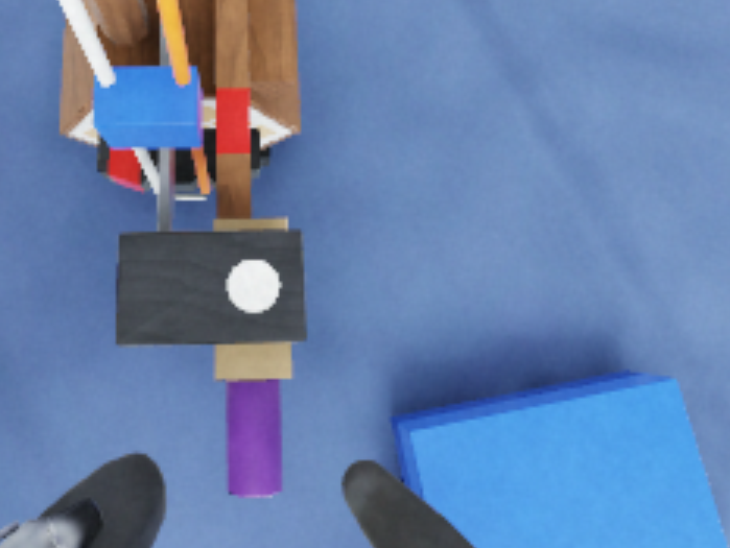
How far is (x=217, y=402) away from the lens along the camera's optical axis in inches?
9.18

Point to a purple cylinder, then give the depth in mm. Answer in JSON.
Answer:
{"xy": [252, 396], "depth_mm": 139}

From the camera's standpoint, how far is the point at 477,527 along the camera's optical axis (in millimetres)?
224

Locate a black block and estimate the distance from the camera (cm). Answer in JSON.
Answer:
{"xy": [252, 264], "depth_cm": 12.3}

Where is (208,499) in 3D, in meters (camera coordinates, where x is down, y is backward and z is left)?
(0.085, -0.231, 0.063)

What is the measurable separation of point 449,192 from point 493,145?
1.17 inches

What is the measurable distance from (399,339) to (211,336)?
0.14 metres

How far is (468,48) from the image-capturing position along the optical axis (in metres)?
0.27

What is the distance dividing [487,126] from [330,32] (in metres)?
0.08

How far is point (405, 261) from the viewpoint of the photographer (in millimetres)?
253

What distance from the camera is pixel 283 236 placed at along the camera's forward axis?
4.90 inches

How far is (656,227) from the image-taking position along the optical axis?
0.915 ft

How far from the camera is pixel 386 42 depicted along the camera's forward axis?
25.8 centimetres

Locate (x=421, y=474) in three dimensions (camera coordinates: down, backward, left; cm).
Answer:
(6.7, -22.0, -1.6)

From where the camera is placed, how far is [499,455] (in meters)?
0.23
